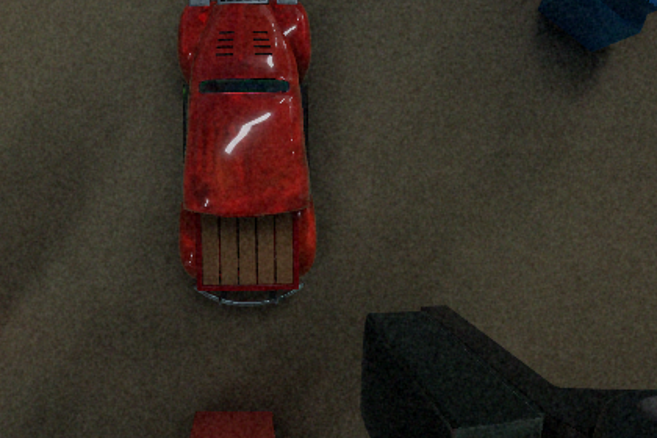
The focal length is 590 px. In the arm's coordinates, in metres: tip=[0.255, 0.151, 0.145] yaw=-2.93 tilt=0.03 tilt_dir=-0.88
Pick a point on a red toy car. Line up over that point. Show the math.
Red toy car: pixel (232, 155)
Spot straight below the gripper: (209, 272)
Error right in the image ≈ 0.009 m
Error up in the image ≈ 0.039 m
Image right, in the arm's axes = (cos(yaw), sin(yaw)) = (cos(-2.93), sin(-2.93)) = (-0.978, -0.210)
Image up, in the arm's axes = (-sin(yaw), cos(yaw)) = (0.210, -0.978)
Move = error right × image right + error up × image up = 0.009 × (-0.978, -0.210) + 0.039 × (0.210, -0.978) = (-0.001, -0.040) m
Goal = tip + move = (0.255, 0.151) + (-0.001, -0.040) = (0.254, 0.111) m
Distance to move = √((-0.001)² + (-0.040)²) = 0.040 m
Lined up before the move (within 0.02 m)? 0.040 ≥ 0.02, so no
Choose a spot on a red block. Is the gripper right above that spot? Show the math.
Red block: pixel (240, 432)
Spot straight below the gripper: (209, 272)
Error right in the image ≈ 0.010 m
Error up in the image ≈ -0.063 m
Image right, in the arm's axes = (cos(yaw), sin(yaw)) = (cos(-2.93), sin(-2.93)) = (-0.978, -0.210)
Image up, in the arm's axes = (-sin(yaw), cos(yaw)) = (0.210, -0.978)
Move = error right × image right + error up × image up = 0.010 × (-0.978, -0.210) + (-0.063) × (0.210, -0.978) = (-0.023, 0.060) m
Goal = tip + move = (0.255, 0.151) + (-0.023, 0.060) = (0.232, 0.211) m
Distance to move = √((-0.023)² + 0.060²) = 0.064 m
Lined up (within 0.02 m)? 0.064 ≥ 0.02, so no
